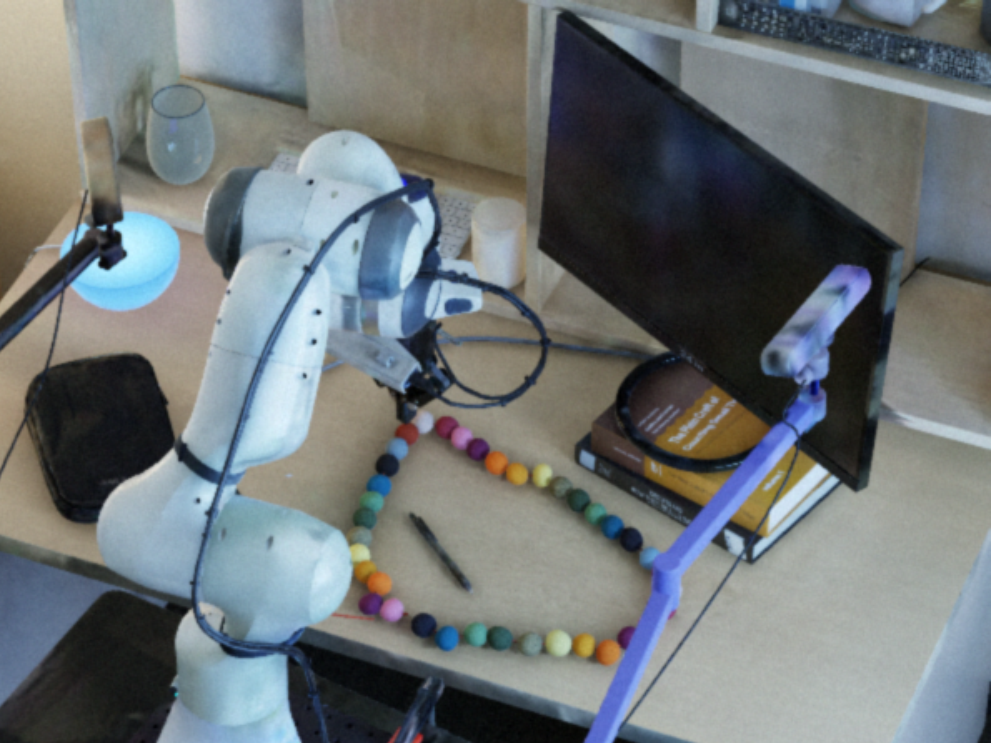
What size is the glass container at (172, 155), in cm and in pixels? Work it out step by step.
True size ≈ 12.2 cm
Opposite edges: (180, 85), (180, 184)
Size in the image = 184 - 85 = 99 px
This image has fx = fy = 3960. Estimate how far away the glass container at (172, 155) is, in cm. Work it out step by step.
Distance from the camera = focal length * true size / size in the image = 3960 * 12.2 / 99 = 488.0 cm
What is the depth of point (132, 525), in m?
3.826
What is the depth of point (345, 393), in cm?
463.1
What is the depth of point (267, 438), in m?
3.792
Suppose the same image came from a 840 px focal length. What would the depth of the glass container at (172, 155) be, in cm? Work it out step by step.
Distance from the camera = focal length * true size / size in the image = 840 * 12.2 / 99 = 103.5 cm
